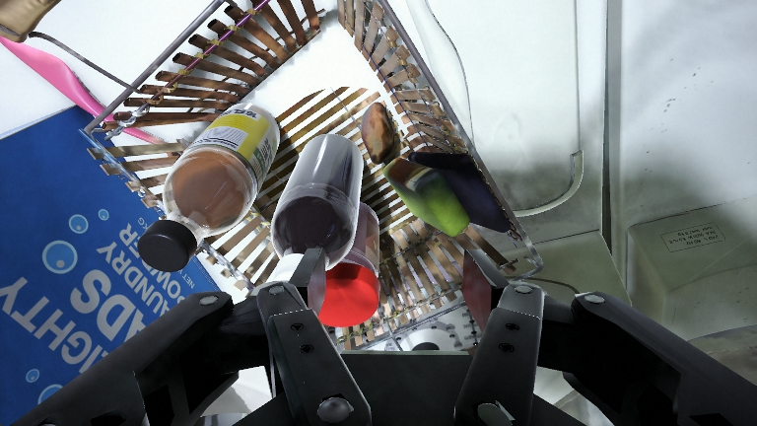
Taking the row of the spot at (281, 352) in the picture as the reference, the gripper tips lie above it.
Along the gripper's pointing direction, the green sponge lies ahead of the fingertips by 0.169 m.
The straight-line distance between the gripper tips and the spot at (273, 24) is 0.228 m.
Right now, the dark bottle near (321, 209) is 0.116 m from the gripper tips.
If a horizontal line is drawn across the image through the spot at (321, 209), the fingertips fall below it.
